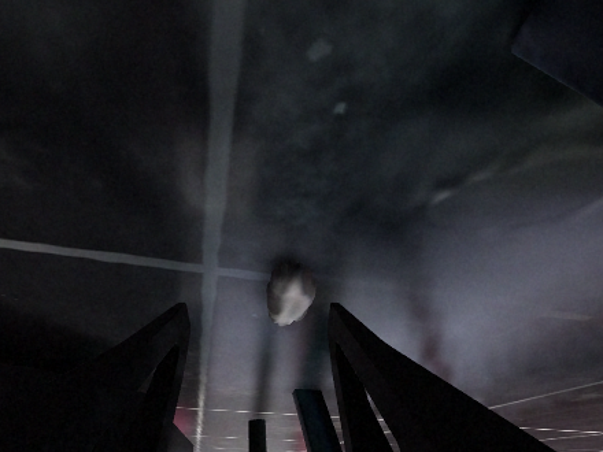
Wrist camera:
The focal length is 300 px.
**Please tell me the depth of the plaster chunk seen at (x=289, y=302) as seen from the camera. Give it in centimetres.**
15.5 cm

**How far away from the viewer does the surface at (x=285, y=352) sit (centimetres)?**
24.0 cm

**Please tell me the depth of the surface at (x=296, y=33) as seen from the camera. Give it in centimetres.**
7.9 cm

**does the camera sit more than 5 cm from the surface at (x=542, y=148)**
Yes

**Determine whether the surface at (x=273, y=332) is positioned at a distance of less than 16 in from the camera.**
Yes

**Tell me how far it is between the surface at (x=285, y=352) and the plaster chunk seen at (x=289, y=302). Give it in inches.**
4.3 in

